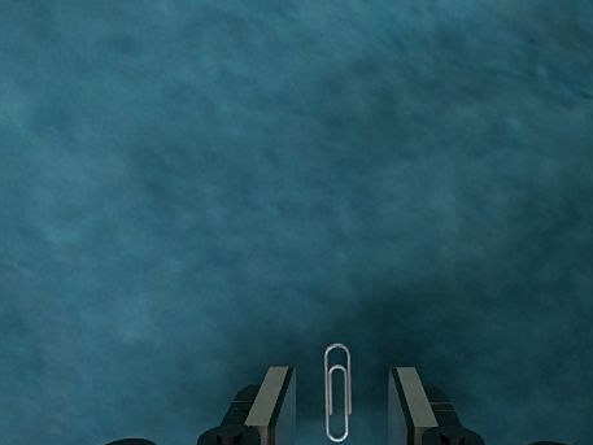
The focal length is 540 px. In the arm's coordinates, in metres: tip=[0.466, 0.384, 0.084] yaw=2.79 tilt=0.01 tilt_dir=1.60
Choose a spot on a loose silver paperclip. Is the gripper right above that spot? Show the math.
Loose silver paperclip: pixel (328, 391)
Spot straight below the gripper: (342, 388)
Error right in the picture ≈ -0.004 m
Error up in the picture ≈ 0.001 m
Picture right, in the arm's axes = (cos(yaw), sin(yaw)) = (cos(2.79), sin(2.79)) = (-0.939, 0.344)
Picture up, in the arm's axes = (-sin(yaw), cos(yaw)) = (-0.344, -0.939)
Move = error right × picture right + error up × picture up = -0.004 × (-0.939, 0.344) + 0.001 × (-0.344, -0.939) = (0.003, -0.002) m
Target = tip + move = (0.466, 0.384) + (0.003, -0.002) = (0.469, 0.382) m
Length of the move = √(0.003² + (-0.002)²) = 0.004 m
Lined up (within 0.02 m)? 0.004 < 0.02, so yes
